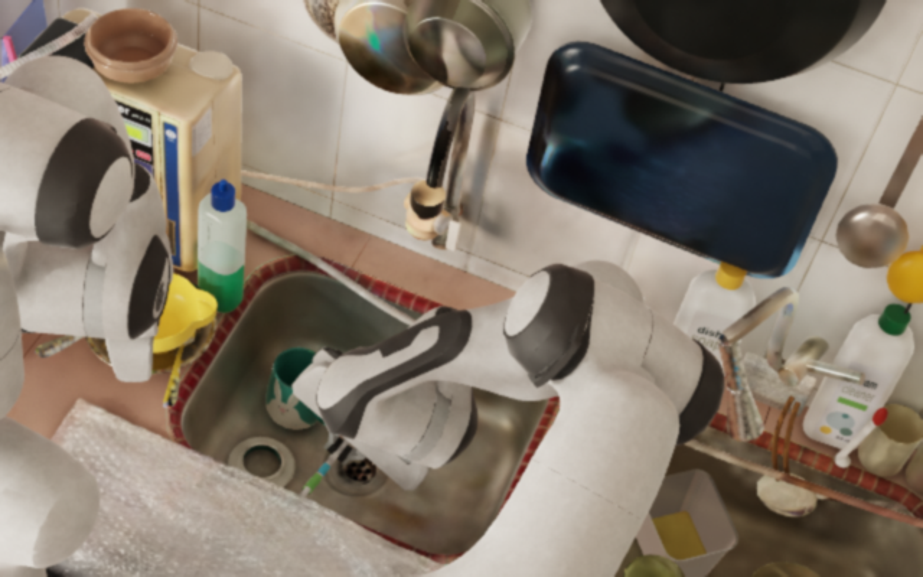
Measure the dark blue tray for me, longest side.
(A) 0.2 m
(B) 0.6 m
(C) 0.3 m
=> C
I'm curious how wide the brown dish at (127, 31) is. (Unit: m) Roughly is fine.
=> 0.1 m
Range to the dark blue tray?
(A) 1.0 m
(B) 1.8 m
=> B
How far off is the green liquid bottle at (230, 261) from whoever took this picture?
(A) 1.1 m
(B) 1.9 m
=> B
How far from the camera would you say the brown dish at (127, 31) is?
(A) 3.2 m
(B) 1.8 m
(C) 1.1 m
=> B
